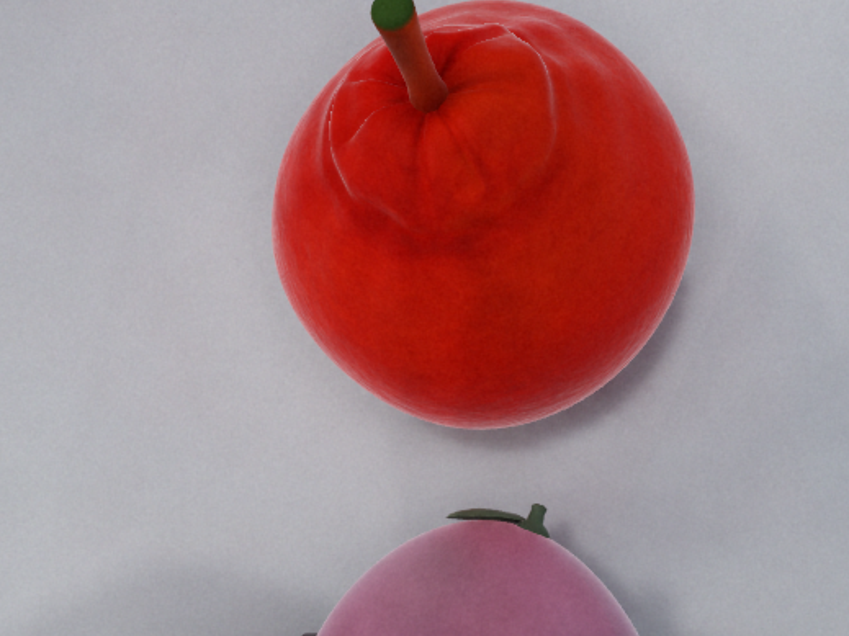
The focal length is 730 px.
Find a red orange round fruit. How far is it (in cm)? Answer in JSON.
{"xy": [414, 210], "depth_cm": 10.5}
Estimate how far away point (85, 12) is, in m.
0.186
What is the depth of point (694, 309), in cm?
18.1
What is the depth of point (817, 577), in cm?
17.6
